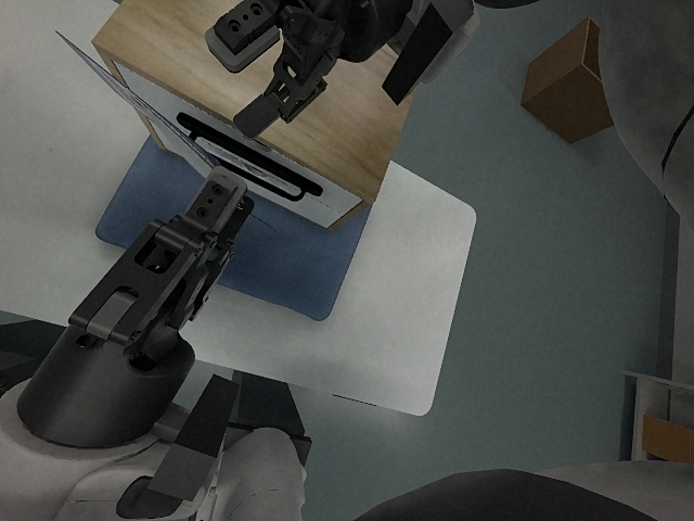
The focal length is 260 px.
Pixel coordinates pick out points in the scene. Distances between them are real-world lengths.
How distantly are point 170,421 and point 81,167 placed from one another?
514mm

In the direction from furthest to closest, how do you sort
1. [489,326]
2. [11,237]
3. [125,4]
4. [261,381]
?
[489,326] → [261,381] → [11,237] → [125,4]

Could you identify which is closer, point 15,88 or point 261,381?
point 15,88

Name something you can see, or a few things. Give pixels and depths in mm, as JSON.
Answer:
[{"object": "product tag", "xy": [196, 164], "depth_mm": 192}]

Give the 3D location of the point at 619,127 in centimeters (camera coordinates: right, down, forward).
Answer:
(9.5, -4.6, 9.0)

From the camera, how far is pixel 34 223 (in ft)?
1.381

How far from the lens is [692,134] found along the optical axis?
2.40 inches

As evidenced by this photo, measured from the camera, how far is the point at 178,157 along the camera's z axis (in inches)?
18.45

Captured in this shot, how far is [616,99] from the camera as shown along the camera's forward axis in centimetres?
8.7

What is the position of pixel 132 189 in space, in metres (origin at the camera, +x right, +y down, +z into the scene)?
(-0.363, -0.120, 0.438)

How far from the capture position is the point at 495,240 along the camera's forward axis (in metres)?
1.774

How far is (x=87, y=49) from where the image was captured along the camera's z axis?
46.8 cm

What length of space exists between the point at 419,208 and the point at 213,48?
60.8cm

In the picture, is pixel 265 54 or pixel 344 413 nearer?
pixel 265 54

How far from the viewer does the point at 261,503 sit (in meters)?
0.344

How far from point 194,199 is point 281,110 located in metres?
0.134

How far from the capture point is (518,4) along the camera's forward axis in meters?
0.221

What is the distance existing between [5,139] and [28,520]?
0.589 meters
